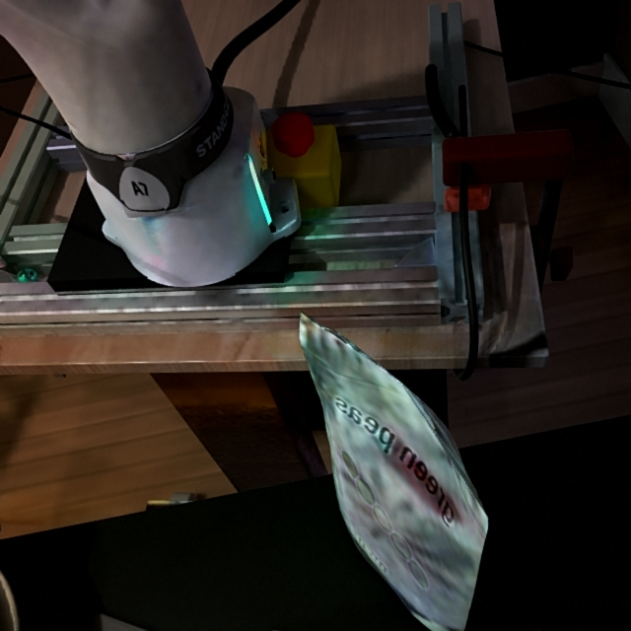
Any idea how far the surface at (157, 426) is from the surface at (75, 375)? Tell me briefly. Straight line: 0.26 metres.
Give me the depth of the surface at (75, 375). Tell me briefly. Estimated at 1.53 metres.
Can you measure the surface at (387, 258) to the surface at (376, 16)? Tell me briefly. It's about 0.40 metres.
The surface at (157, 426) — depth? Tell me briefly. Looks like 1.42 metres.
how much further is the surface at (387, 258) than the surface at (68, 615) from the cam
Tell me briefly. It's 0.15 metres deeper.
